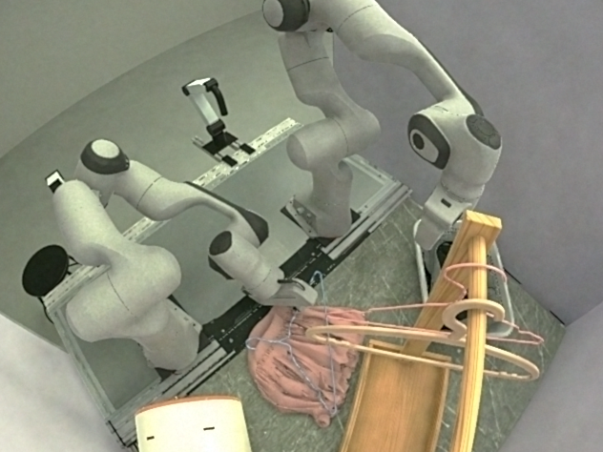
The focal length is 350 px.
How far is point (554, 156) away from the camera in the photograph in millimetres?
716

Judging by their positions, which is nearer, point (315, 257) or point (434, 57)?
point (434, 57)

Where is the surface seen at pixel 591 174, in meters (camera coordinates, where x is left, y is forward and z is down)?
(-0.704, 0.652, -0.143)

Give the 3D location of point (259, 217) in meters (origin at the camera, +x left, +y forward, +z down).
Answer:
(0.105, 0.873, -0.020)

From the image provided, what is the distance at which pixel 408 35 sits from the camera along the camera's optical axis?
0.604m

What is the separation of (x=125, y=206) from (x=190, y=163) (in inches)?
22.15

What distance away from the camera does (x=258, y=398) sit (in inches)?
31.78

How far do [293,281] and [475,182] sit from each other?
440 mm

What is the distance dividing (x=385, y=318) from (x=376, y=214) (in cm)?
36.3

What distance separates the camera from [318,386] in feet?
2.654

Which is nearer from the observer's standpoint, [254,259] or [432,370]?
[254,259]

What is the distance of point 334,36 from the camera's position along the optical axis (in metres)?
1.012

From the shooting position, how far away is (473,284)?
379mm

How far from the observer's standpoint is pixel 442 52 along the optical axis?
31.50 inches

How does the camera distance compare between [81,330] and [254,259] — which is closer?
[81,330]

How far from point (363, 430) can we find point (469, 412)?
1.819 feet

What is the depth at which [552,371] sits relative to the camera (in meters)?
0.788
